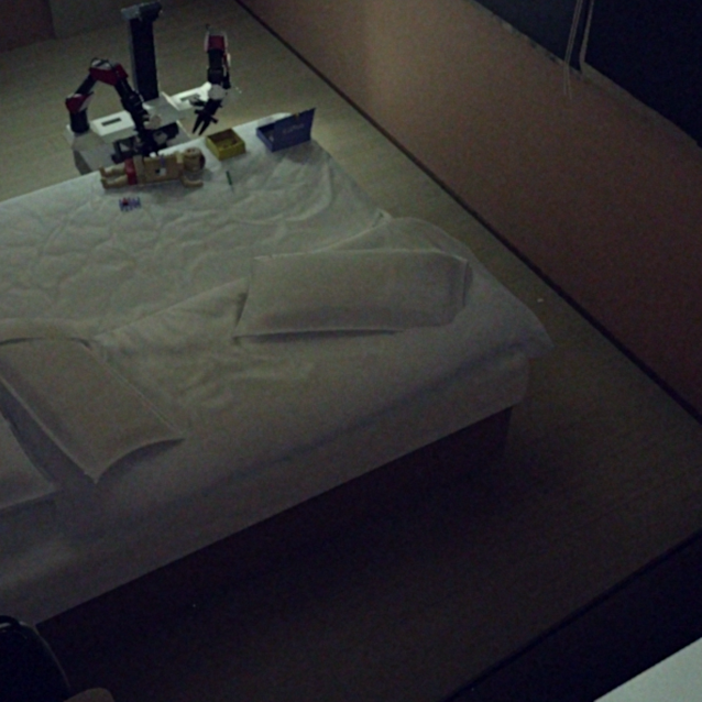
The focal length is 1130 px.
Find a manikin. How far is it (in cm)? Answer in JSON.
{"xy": [152, 169], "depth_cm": 453.1}
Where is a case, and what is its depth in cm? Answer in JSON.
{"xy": [296, 134], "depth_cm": 482.2}
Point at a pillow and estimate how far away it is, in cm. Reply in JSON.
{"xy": [76, 419], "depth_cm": 339.1}
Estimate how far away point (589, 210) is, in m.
4.611
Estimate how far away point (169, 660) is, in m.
3.714
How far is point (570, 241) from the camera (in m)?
4.796
